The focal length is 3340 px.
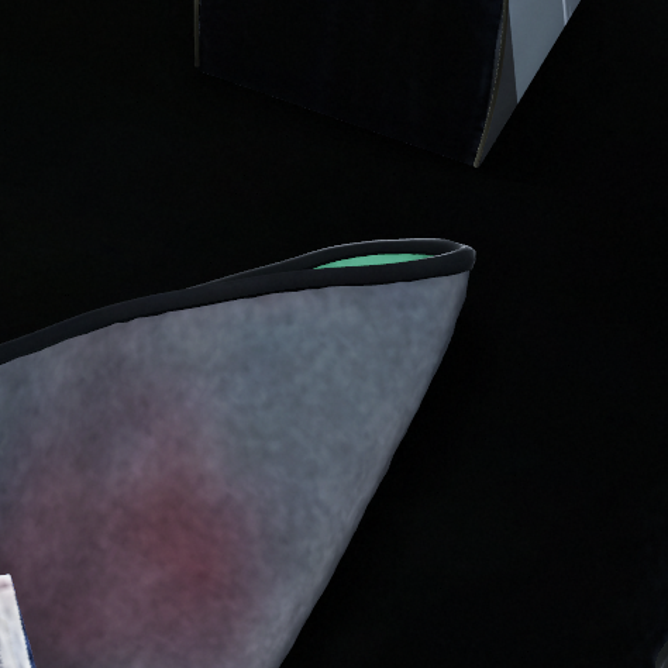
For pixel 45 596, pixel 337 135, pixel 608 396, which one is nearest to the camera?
pixel 45 596

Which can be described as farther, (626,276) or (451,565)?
(626,276)

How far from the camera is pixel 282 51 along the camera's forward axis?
1140mm

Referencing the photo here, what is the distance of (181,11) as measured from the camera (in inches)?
46.68

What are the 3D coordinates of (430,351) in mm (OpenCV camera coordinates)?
(30, 5, 1022)

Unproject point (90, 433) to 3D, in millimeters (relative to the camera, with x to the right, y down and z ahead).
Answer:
(-73, 30, 996)

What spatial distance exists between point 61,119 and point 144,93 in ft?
0.104

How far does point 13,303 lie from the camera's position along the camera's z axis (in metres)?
1.080

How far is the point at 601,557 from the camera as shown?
1.023 metres

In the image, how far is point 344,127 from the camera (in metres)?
1.150

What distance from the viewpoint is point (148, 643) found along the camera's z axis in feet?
3.141

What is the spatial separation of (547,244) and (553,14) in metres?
0.096

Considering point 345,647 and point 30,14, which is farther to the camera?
point 30,14

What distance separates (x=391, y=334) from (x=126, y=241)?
0.125 m

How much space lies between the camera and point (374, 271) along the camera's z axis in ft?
3.361

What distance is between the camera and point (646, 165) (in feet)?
3.765

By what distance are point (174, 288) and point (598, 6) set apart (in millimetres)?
213

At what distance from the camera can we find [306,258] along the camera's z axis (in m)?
1.076

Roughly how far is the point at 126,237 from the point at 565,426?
0.530ft

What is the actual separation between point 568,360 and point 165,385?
0.149 meters

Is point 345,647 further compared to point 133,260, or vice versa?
point 133,260

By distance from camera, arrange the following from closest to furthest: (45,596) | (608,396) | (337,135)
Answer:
1. (45,596)
2. (608,396)
3. (337,135)

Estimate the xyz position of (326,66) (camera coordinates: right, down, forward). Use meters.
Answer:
(-0.003, -0.091, 1.137)
